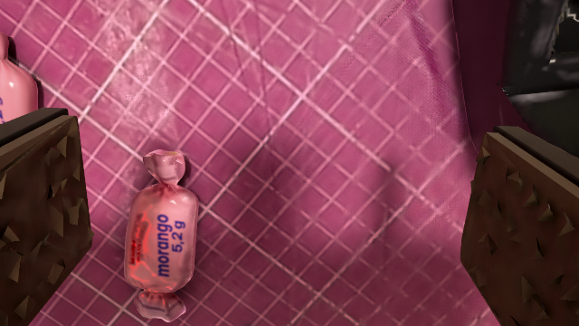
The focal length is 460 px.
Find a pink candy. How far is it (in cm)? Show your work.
Pixel: (147, 247)
Opposite edges: (125, 233), (196, 238)
Size in the image = √((196 − 125)² + (238 − 233)²) = 71 px
Physical size ≈ 2.2 cm
Depth = focal length × physical size ÷ size in the image = 460 × 2.2 ÷ 71 = 14.3 cm
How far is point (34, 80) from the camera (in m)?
0.15
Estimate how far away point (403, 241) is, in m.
0.16
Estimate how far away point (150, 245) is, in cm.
14.6
